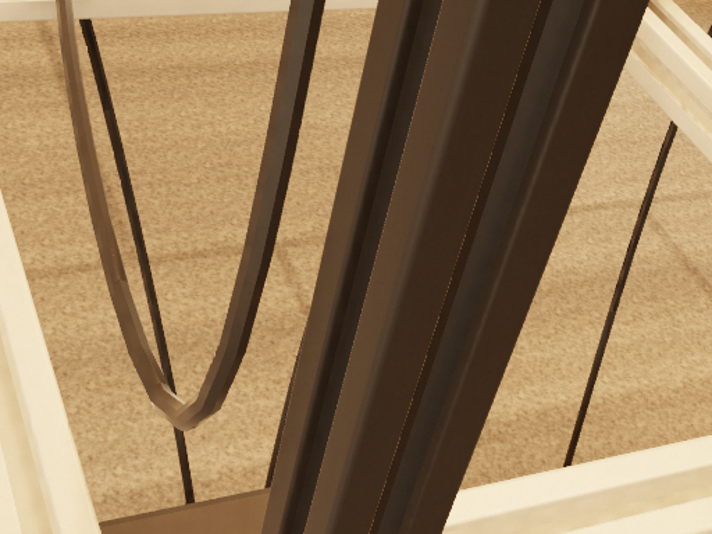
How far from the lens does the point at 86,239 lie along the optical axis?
130.6 centimetres

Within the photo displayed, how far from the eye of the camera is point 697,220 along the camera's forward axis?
5.090 ft

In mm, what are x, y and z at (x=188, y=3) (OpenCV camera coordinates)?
(-48, -76, 347)

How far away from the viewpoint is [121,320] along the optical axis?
224 millimetres

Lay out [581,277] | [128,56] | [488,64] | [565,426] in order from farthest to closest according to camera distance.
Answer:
[128,56], [581,277], [565,426], [488,64]

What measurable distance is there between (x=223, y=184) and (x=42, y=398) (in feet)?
3.938

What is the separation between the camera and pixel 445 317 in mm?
152

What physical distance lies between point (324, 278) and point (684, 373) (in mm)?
1232

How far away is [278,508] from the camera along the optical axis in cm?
18.4

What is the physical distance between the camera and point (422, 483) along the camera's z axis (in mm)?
166

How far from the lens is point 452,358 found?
0.511 ft

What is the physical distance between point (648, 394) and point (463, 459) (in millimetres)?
1168

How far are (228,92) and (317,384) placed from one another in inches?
56.58

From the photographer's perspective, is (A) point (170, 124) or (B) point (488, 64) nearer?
(B) point (488, 64)

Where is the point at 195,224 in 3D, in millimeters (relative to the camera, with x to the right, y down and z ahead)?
(-182, -48, 1359)

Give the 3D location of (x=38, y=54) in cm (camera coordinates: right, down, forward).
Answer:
(-40.9, -27.3, 155.3)

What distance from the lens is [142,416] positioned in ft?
3.724

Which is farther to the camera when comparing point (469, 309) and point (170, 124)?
point (170, 124)

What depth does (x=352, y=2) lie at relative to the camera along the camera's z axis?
368 millimetres

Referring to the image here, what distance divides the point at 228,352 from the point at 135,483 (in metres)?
0.944

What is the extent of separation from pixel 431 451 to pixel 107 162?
1297 mm

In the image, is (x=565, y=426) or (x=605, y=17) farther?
(x=565, y=426)

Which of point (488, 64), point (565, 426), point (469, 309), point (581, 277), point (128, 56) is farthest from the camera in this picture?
point (128, 56)
